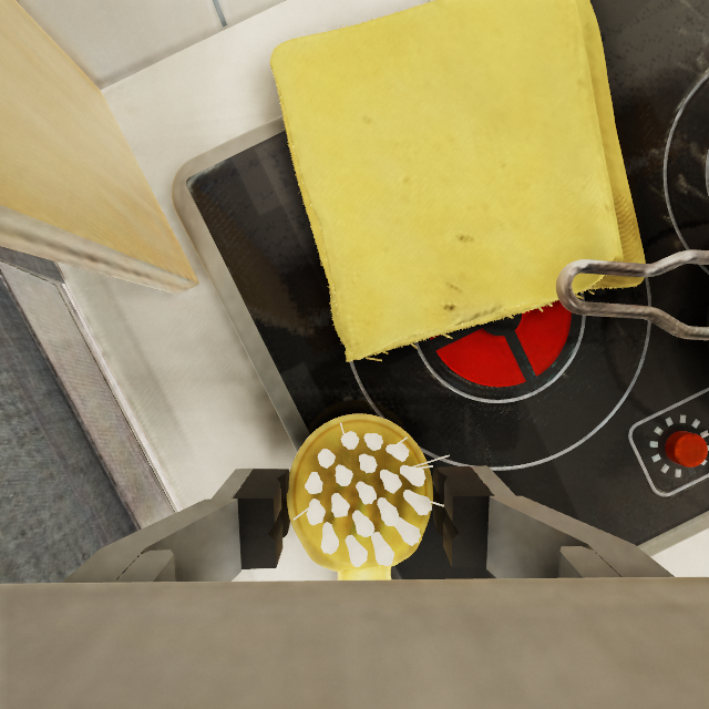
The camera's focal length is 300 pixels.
Of the yellow brush at pixel column 352, row 531 and the spot at pixel column 592, row 419, which has the smaller depth?
a: the spot at pixel column 592, row 419
b: the yellow brush at pixel column 352, row 531
b: the yellow brush at pixel column 352, row 531
What distance is there between the yellow brush at pixel column 352, row 531 and the silver pan at pixel column 666, row 321?
a: 9.5 cm
b: 40.4 cm
c: 19.6 cm
d: 83.1 cm
a: 9.5 cm
How far into the scene is the yellow folded cloth at pixel column 468, row 115, counting from the camera?
a: 9.3 cm
b: 5.6 cm
c: 15.4 cm
a: 9.3 cm
need distance the spot at pixel column 216, row 285 to the yellow folded cloth at pixel column 468, row 115
a: 4.6 cm
b: 9.7 cm
c: 20.7 cm
b: 9.7 cm
So how far away from us is the silver pan at pixel column 666, row 321 in this picture?
a: 10.2 cm
b: 7.2 cm
b: 7.2 cm
The spot at pixel column 592, row 419 to the spot at pixel column 386, row 88, how far?
a: 7.8 cm
b: 12.9 cm
c: 4.7 cm
b: 12.9 cm
If I'm looking through this camera, how far away is the spot at pixel column 216, row 285?
a: 5.0 cm
b: 2.5 cm
c: 10.0 cm
c: 10.0 cm
Say whether the spot at pixel column 386, row 88 is located less than 5.3 cm from the camera that shot this.
a: No
b: Yes
a: No
